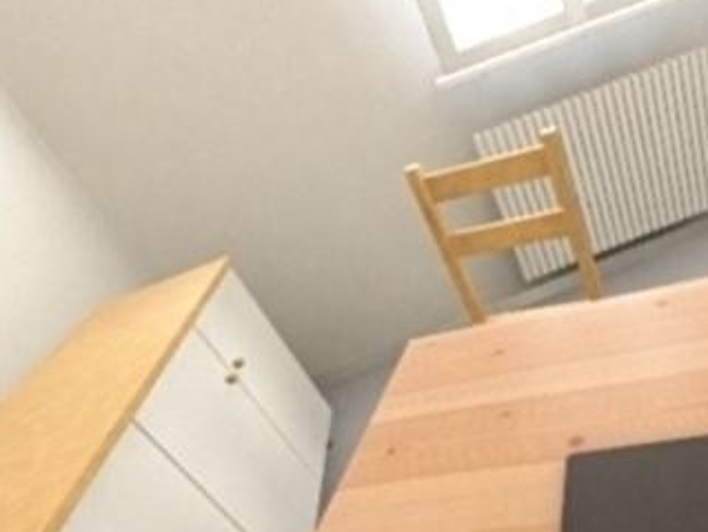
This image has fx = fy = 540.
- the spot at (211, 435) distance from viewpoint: 4.8 feet
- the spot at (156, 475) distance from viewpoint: 4.0 feet
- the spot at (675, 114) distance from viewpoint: 6.4 feet
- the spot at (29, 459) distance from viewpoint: 4.0 feet
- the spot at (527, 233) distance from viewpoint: 4.4 feet
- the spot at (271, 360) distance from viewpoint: 6.3 feet
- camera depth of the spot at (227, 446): 4.9 feet
